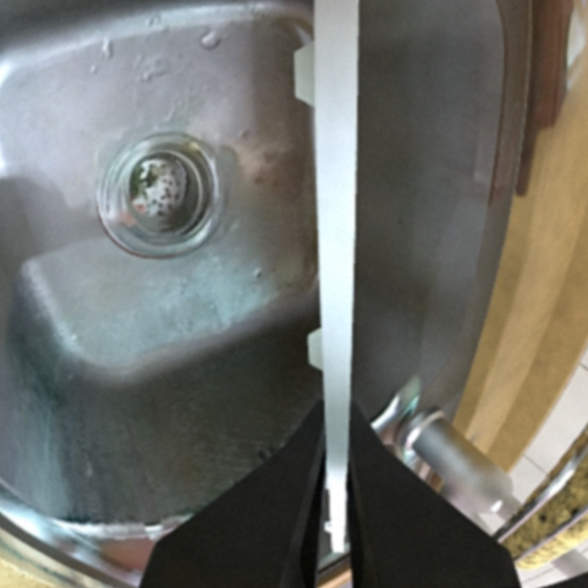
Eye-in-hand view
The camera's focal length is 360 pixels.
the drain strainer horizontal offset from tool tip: left 176 mm
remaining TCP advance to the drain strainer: 228 mm
